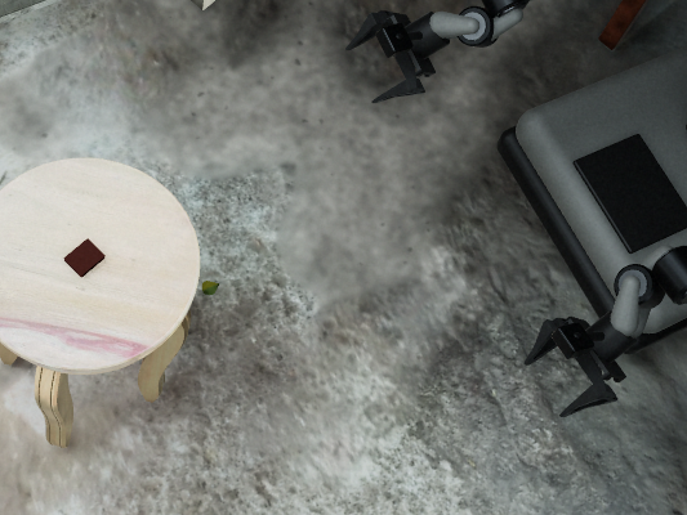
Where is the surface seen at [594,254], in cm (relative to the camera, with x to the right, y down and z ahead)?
(45.2, -0.6, 222.0)

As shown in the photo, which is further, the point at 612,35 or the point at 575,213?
the point at 612,35

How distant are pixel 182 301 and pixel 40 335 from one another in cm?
19.5

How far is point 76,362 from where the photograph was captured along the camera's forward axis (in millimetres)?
1629

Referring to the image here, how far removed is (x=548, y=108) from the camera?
2284mm

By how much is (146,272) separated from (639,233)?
94.9cm

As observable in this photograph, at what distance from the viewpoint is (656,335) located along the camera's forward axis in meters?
2.238

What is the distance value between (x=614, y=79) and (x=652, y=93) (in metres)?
0.077

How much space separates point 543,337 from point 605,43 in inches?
41.32

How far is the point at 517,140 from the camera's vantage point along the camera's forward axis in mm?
2343

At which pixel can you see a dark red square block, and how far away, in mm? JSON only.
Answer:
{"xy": [88, 252], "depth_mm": 1680}

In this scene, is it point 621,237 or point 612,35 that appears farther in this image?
point 612,35

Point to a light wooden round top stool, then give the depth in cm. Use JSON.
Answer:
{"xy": [23, 313], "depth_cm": 164.3}

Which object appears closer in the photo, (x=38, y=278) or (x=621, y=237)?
(x=38, y=278)

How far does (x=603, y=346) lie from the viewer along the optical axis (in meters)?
1.692

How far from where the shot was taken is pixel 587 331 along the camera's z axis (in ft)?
5.625

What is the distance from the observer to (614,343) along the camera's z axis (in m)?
1.688

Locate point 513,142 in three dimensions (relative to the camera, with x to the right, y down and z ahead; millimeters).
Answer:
(323, -219, 2344)

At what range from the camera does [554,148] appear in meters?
2.253
